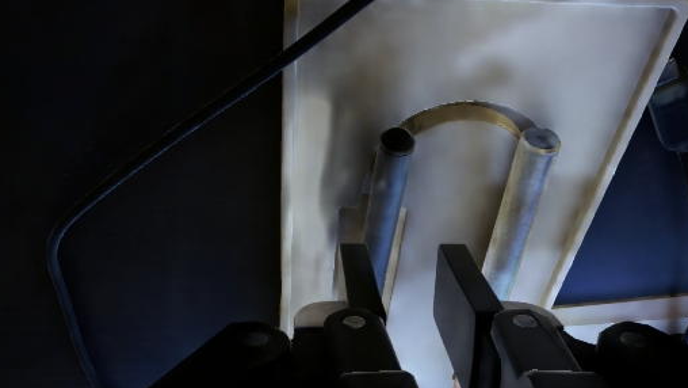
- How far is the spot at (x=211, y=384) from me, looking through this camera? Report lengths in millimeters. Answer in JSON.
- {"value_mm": 107}
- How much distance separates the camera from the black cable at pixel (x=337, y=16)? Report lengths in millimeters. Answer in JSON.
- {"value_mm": 144}
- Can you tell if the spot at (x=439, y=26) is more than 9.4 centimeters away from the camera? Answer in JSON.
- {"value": true}
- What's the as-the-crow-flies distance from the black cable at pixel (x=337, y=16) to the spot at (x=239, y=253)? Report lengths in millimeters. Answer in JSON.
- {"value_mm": 111}
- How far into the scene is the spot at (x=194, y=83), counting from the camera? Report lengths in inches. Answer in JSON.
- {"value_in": 7.1}
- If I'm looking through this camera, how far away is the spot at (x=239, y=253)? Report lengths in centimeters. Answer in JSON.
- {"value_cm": 23.0}
